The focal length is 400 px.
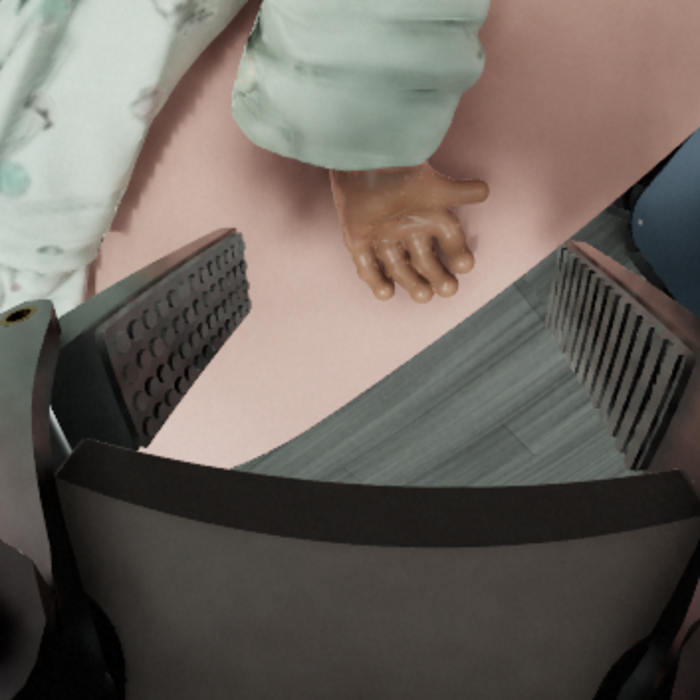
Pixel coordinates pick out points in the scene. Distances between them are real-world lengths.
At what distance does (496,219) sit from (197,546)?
5.03 inches

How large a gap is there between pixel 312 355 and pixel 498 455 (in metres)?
1.12

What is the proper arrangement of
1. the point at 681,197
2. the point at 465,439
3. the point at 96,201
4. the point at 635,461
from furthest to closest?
the point at 465,439
the point at 681,197
the point at 96,201
the point at 635,461

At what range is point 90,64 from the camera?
73 mm

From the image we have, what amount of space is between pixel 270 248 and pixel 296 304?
22 millimetres

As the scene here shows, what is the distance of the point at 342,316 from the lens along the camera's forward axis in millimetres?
147

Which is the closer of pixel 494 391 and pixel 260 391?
pixel 260 391

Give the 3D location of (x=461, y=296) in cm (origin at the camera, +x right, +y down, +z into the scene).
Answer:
(3.9, -1.9, 13.7)

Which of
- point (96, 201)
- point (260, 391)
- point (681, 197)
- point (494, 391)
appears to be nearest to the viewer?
point (96, 201)

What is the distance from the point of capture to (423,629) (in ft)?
0.06

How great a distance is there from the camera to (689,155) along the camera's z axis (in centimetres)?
44.8

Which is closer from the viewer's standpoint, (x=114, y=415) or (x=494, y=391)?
(x=114, y=415)

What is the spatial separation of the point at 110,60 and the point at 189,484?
0.11 metres

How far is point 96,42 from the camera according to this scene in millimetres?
69

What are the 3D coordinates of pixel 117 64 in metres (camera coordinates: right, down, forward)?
(-0.065, -0.071, 0.076)

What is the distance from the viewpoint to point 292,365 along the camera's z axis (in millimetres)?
160

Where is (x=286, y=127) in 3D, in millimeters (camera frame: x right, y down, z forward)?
(-17, -54, 90)

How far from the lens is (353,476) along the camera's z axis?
1.24 meters

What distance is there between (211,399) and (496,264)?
5.22 inches

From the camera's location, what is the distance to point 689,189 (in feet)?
1.56

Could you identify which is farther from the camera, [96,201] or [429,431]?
[429,431]

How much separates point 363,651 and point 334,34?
0.323 feet

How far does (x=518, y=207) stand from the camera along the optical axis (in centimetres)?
11.9
